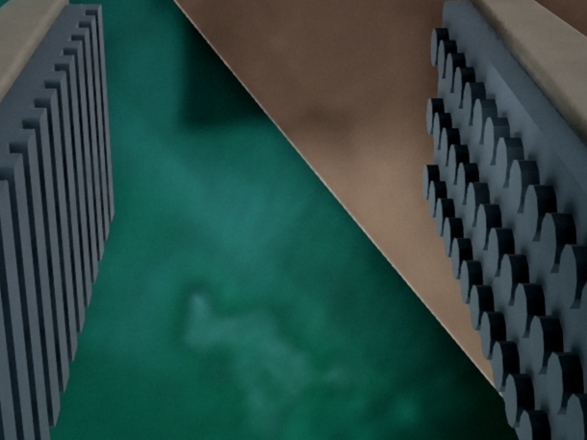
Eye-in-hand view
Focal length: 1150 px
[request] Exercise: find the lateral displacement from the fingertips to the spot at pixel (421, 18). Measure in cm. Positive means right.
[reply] 1.5
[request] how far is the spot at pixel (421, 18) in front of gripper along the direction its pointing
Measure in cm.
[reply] 1.4
